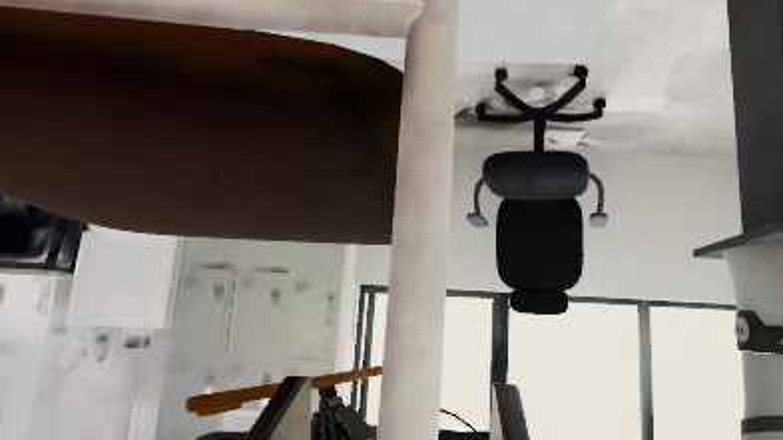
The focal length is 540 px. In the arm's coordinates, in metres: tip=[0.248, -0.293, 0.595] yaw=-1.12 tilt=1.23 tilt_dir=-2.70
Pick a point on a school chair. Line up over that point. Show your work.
School chair: pixel (96, 84)
Where the gripper would land: above the picture
Offset right in the picture ≈ -0.128 m
Offset up in the picture ≈ -0.025 m
Picture right, in the arm's axes = (cos(yaw), sin(yaw)) = (cos(-1.12), sin(-1.12)) = (0.436, -0.900)
Picture up, in the arm's axes = (-sin(yaw), cos(yaw)) = (0.900, 0.436)
Move = offset right × picture right + offset up × picture up = -0.128 × (0.436, -0.900) + (-0.025) × (0.900, 0.436) = (-0.078, 0.104) m
Target = tip + move = (0.248, -0.293) + (-0.078, 0.104) = (0.170, -0.189) m
Distance to move = √((-0.078)² + 0.104²) = 0.130 m
Lined up before the move (within 0.02 m)? 0.130 ≥ 0.02, so no
